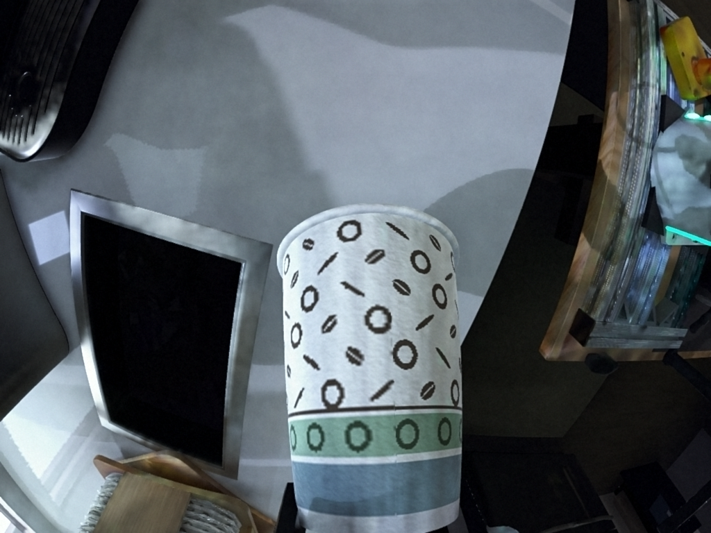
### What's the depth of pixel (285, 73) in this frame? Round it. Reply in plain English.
The depth is 17 cm.

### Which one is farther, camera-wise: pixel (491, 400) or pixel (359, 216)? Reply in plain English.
Pixel (491, 400), by depth.

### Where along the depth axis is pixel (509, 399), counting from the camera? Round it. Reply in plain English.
Roughly 138 cm.

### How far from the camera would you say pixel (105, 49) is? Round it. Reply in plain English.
14 cm.

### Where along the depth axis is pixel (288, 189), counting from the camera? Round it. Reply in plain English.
I'd estimate 19 cm.

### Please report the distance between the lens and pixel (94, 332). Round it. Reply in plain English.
The depth is 24 cm.

